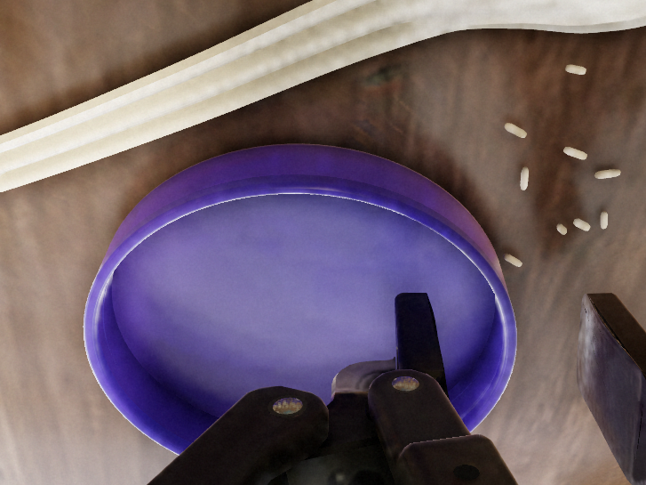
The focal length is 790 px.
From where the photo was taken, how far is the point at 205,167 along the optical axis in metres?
0.16

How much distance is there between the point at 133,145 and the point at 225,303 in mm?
47

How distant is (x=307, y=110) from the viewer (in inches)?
6.05

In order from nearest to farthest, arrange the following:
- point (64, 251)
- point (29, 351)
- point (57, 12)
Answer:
point (57, 12) → point (64, 251) → point (29, 351)

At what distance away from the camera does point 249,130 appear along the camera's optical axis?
0.16 m

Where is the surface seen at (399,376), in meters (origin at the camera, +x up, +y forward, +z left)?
(-0.021, 0.125, -0.012)

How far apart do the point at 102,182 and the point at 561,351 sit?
0.12 m

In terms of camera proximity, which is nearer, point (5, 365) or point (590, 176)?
point (590, 176)

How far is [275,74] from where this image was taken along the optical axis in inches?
5.68

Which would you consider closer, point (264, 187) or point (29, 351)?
point (264, 187)

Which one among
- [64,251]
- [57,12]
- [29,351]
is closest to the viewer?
[57,12]

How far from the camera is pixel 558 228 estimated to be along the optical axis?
16.8 cm

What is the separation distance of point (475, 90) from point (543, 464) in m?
0.12

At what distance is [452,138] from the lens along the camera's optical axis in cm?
15.7

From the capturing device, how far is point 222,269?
0.18 metres

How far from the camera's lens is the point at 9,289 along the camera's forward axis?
7.29 inches

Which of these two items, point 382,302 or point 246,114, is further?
point 382,302

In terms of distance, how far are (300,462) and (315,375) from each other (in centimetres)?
8.1

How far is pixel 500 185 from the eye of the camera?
16.4cm

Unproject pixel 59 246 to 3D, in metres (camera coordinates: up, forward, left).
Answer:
(-0.001, 0.177, 0.058)

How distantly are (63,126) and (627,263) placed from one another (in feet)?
0.40

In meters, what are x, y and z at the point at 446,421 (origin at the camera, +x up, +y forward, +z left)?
(-0.025, 0.112, -0.017)

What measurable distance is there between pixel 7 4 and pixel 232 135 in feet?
0.15
